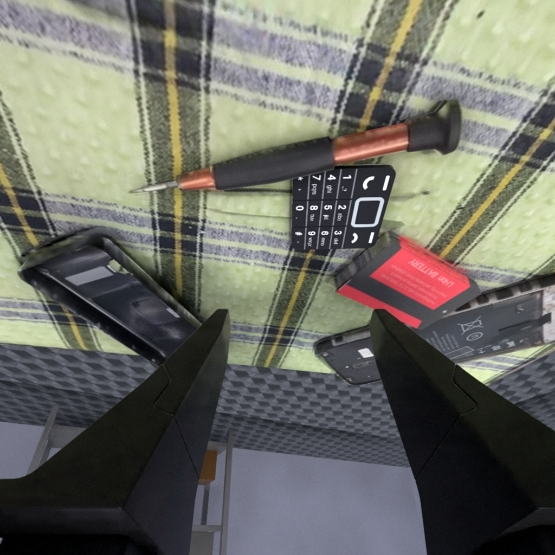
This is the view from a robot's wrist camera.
(1) Which is closest to the pincers, the black phone back cover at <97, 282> or the black keypad?
Solution: Between the black keypad and the black phone back cover, the end-of-arm tool is nearest to the black keypad.
(2) How far do the arm's fingertips sit from the screwdriver?
Solution: Right now, the screwdriver is 0.06 metres from the gripper tips.
(3) How far is the surface at <343, 378> beyond where the jaws currently end, along the gripper axis?
Solution: The surface at <343, 378> lies ahead of the gripper tips, along the gripper axis, by 0.08 metres.
(4) The surface at <348, 335>, left or right of the fingertips, and how much?
Solution: The lateral offset of the surface at <348, 335> from the gripper fingertips is 0.04 metres to the right.
(5) Is the closest approach of the TCP's axis to the surface at <139, 314> within 0.05 metres?
Solution: No
(6) can u tell if the surface at <343, 378> is left or right of gripper
Solution: To bring the tool in line with the surface at <343, 378>, nudge it right.
